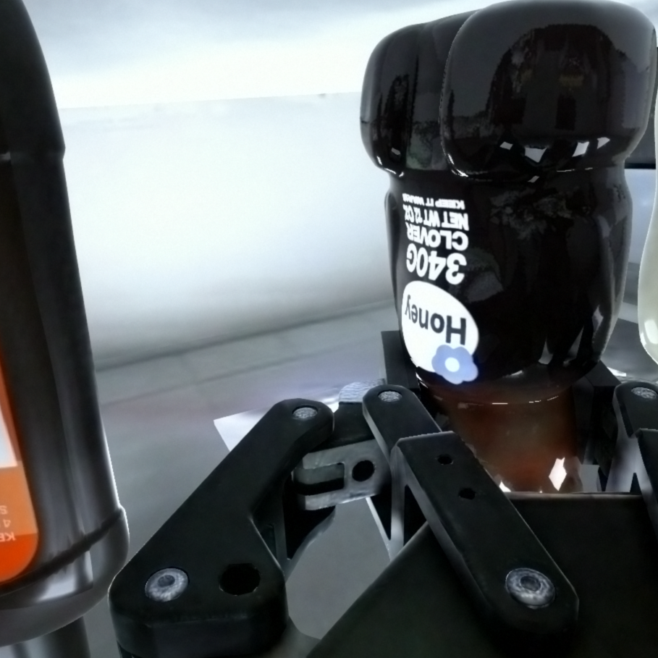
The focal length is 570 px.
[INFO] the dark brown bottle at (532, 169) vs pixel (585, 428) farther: Pixel (585, 428)
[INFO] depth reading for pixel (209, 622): 3 in
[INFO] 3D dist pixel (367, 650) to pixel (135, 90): 13 in
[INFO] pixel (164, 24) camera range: 6 in
